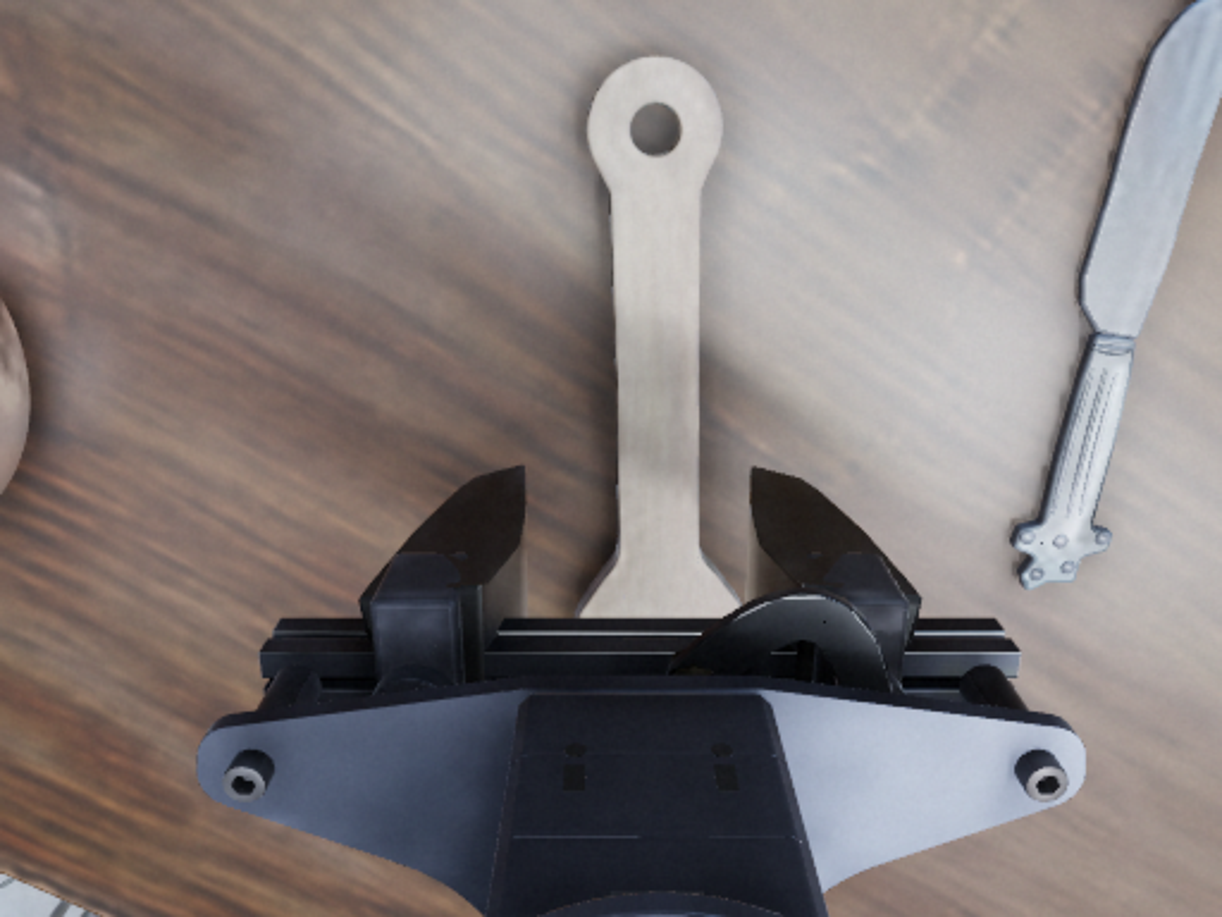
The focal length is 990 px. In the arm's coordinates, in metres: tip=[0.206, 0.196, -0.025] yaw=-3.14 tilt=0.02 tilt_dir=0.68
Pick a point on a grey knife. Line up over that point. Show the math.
Grey knife: at (1149, 163)
Spot straight below the gripper: (631, 475)
Error right in the picture: about 0.097 m
Error up in the picture: about 0.062 m
Picture right, in the arm's axes = (cos(yaw), sin(yaw)) = (cos(-3.14), sin(-3.14)) = (-1.000, -0.002)
Picture up, in the arm's axes = (-sin(yaw), cos(yaw)) = (0.002, -1.000)
Move = error right * picture right + error up * picture up = 0.097 * (-1.000, -0.002) + 0.062 * (0.002, -1.000) = (-0.097, -0.062) m
Target = tip + move = (0.206, 0.196) + (-0.097, -0.062) = (0.109, 0.134) m
Length of the move = sqrt((-0.097)^2 + (-0.062)^2) = 0.115 m
Already lined up (within 0.02 m)? 0.115 >= 0.02, so no
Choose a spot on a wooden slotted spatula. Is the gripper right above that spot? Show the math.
Wooden slotted spatula: at (664, 586)
Spot straight below the gripper: (631, 475)
Error right in the picture: about 0.007 m
Error up in the picture: about -0.025 m
Picture right, in the arm's axes = (cos(yaw), sin(yaw)) = (cos(-3.14), sin(-3.14)) = (-1.000, -0.002)
Picture up, in the arm's axes = (-sin(yaw), cos(yaw)) = (0.002, -1.000)
Move = error right * picture right + error up * picture up = 0.007 * (-1.000, -0.002) + (-0.025) * (0.002, -1.000) = (-0.007, 0.025) m
Target = tip + move = (0.206, 0.196) + (-0.007, 0.025) = (0.199, 0.221) m
Length of the move = sqrt((-0.007)^2 + 0.025^2) = 0.026 m
Lined up (within 0.02 m)? 0.026 >= 0.02, so no
